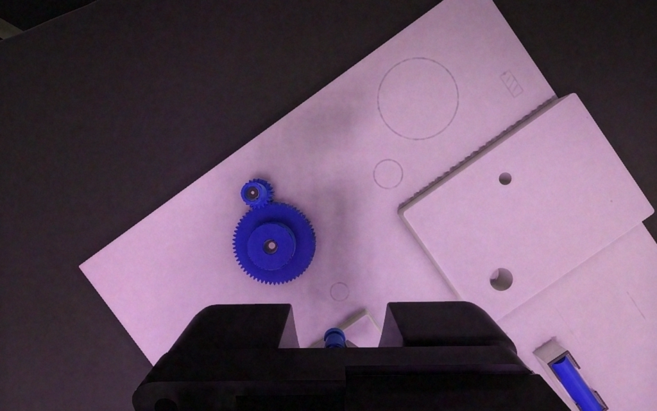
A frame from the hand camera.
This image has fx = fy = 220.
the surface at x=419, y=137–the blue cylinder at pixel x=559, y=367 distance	0.20 m
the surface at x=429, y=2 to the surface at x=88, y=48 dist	0.27 m
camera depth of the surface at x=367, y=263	0.18 m
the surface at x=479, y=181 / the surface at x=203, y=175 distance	0.21 m
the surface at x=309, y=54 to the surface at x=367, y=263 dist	0.17 m
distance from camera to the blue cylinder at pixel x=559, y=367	0.16 m
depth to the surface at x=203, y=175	0.17 m
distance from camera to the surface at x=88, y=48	0.17 m
